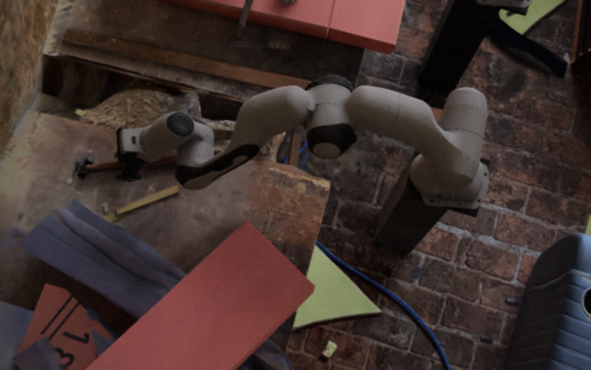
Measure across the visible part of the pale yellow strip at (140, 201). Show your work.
Actual span ≈ 18.2 cm
Edges: (117, 211), (178, 188)
Apparent span = √((178 - 117)² + (211 - 188)²) = 65 px
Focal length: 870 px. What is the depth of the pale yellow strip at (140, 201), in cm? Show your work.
Depth = focal length × actual span / apparent span = 870 × 18.2 / 65 = 243.6 cm
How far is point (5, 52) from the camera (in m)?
2.298
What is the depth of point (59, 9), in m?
2.564
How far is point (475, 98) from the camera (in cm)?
212.2
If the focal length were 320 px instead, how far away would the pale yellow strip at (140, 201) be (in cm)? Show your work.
Depth = focal length × actual span / apparent span = 320 × 18.2 / 65 = 89.6 cm
